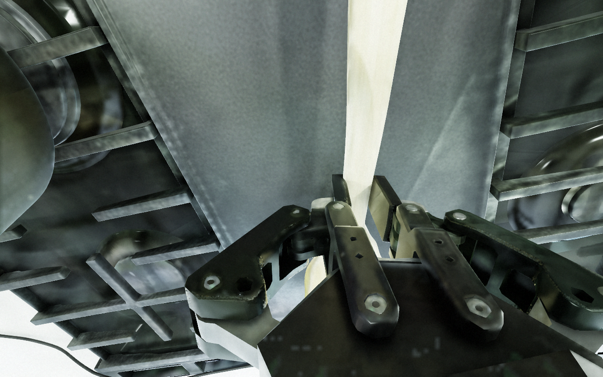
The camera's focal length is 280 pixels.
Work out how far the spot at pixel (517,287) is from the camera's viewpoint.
The depth is 0.107 m.
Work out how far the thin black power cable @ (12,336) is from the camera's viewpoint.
The depth is 0.381 m.
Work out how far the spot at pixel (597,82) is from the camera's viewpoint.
The depth is 0.229 m.
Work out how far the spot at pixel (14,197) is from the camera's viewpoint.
The depth is 0.159 m.
